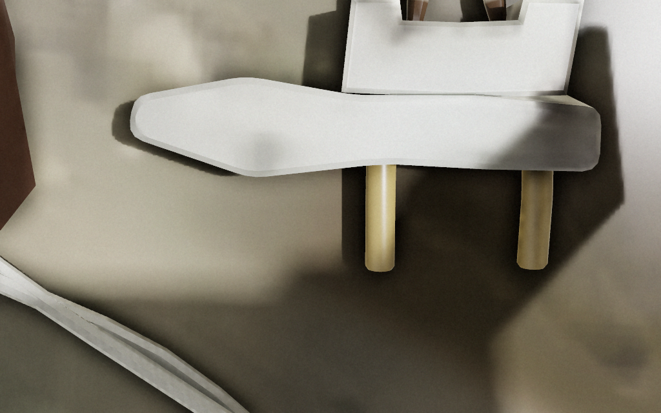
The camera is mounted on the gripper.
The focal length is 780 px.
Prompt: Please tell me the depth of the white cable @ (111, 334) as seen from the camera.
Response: 0.109 m

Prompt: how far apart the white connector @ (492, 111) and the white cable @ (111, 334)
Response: 0.060 m

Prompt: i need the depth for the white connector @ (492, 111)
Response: 0.094 m

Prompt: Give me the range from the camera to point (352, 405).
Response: 0.114 m

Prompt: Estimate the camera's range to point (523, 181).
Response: 0.102 m

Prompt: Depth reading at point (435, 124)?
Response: 0.094 m

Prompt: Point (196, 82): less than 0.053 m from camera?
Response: nope

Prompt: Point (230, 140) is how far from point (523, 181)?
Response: 0.038 m

